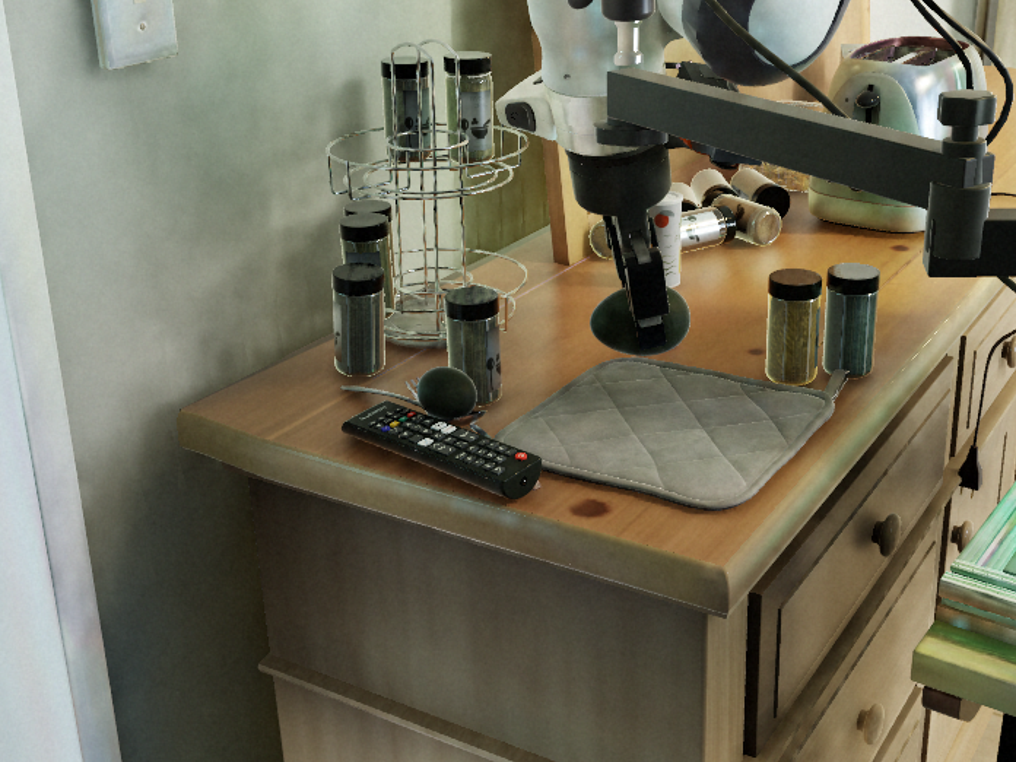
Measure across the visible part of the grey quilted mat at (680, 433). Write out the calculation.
Actual span: about 22.9 cm
Endpoints: (510, 423), (805, 442)
Span in pixels = sqrt((805 - 510)^2 + (442 - 423)^2) = 296 px
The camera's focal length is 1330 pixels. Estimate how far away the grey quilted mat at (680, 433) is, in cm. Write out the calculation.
Depth = focal length * actual span / span in pixels = 1330 * 22.9 / 296 = 102.9 cm
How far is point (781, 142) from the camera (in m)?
0.609
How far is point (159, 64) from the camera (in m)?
1.031
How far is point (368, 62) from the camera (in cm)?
125.2
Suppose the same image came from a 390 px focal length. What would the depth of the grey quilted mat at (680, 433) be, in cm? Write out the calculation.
Depth = focal length * actual span / span in pixels = 390 * 22.9 / 296 = 30.2 cm
